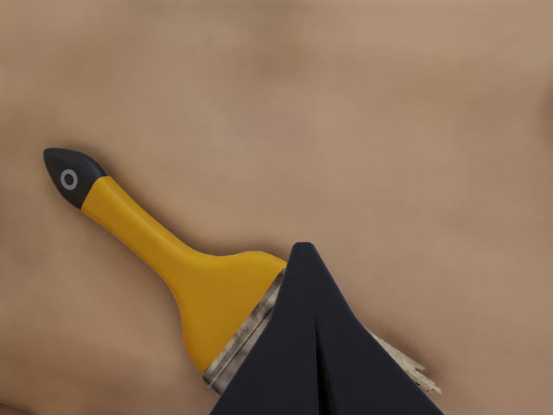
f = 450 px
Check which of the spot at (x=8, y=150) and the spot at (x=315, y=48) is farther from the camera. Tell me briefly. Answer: The spot at (x=8, y=150), it's more distant.
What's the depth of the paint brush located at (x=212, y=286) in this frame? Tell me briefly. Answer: It's about 20.6 cm away.
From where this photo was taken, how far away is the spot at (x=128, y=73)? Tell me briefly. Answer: Maybe 21.7 cm.
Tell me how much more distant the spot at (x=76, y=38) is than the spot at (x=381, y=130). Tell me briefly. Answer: Around 3.5 cm, I think.
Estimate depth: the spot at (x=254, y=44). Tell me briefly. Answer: It's 19.6 cm away.
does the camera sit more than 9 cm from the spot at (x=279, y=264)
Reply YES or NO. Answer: YES
